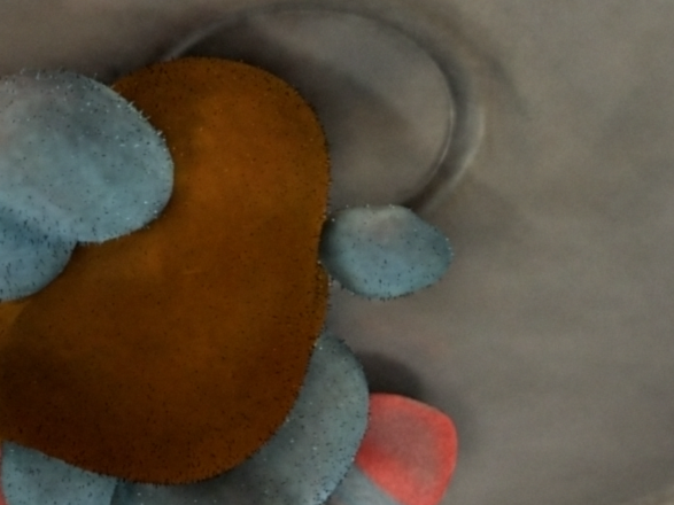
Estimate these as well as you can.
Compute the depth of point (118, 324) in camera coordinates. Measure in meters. Roughly 0.118 metres.
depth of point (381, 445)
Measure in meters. I'd estimate 0.175 metres.
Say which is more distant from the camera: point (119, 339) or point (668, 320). The more distant is point (668, 320).
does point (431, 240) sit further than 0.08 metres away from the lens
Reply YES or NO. YES
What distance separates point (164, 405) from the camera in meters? Maybe 0.120 metres.
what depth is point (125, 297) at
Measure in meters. The camera is 0.118 metres from point (125, 297).
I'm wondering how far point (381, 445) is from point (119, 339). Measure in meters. approx 0.065 metres
